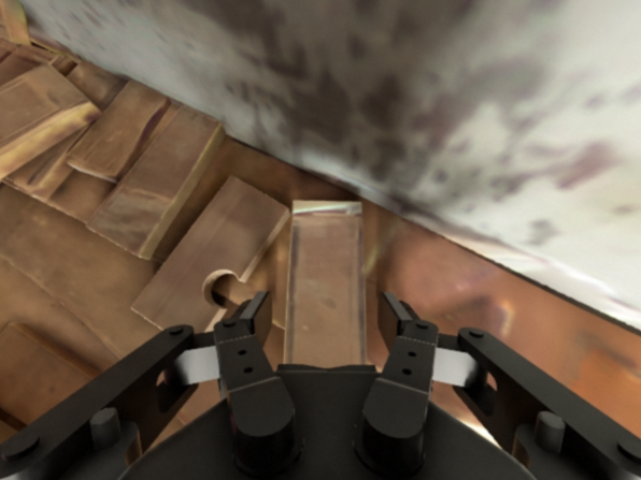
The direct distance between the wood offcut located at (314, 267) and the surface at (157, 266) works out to four inches.
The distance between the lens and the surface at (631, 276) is five inches.
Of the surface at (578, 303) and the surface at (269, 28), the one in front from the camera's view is the surface at (269, 28).
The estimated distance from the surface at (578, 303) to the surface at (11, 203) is fifteen inches.
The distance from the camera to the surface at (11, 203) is seven inches.
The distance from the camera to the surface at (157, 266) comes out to seven inches.
